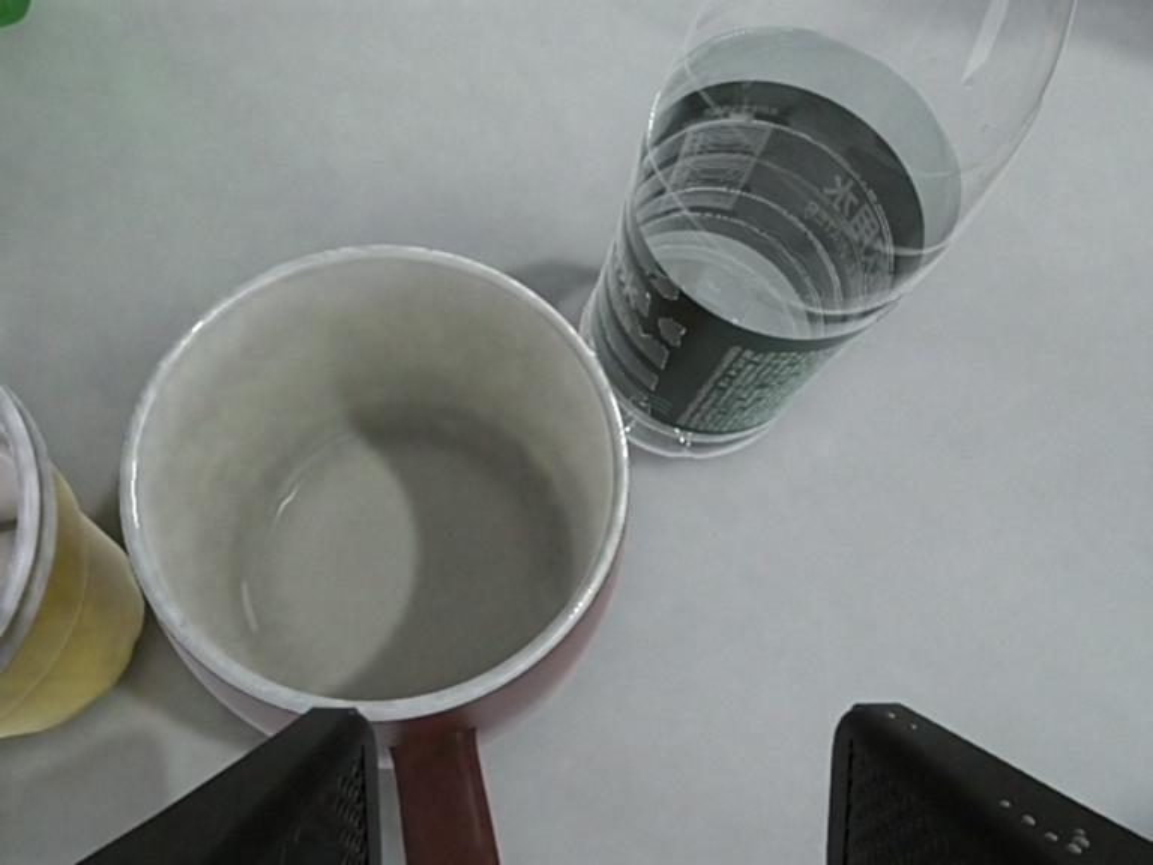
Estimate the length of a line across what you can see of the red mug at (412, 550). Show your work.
Physical size ≈ 7.8 cm
Opposite edges: (127, 431), (597, 628)
Size in the image = √((597 - 127)² + (628 - 431)²) = 510 px
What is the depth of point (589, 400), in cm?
15.6
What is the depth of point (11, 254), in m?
0.229
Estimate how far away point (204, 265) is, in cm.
23.6
